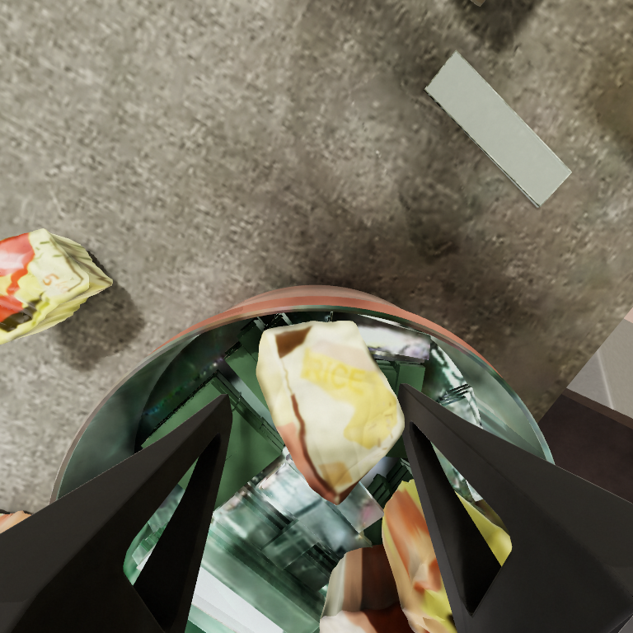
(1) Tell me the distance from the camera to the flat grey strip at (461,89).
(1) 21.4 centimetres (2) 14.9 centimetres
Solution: 2
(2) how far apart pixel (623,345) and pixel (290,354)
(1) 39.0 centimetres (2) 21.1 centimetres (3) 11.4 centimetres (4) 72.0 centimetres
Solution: 4
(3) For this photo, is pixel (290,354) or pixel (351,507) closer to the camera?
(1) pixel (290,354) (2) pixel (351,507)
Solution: 1
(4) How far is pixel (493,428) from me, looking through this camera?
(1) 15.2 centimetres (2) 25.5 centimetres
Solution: 1
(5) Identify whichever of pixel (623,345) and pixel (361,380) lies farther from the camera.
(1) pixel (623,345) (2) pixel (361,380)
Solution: 1
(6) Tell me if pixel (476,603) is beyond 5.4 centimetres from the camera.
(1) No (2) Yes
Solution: 2
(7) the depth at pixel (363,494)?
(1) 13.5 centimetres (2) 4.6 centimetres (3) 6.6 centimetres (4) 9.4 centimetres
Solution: 1
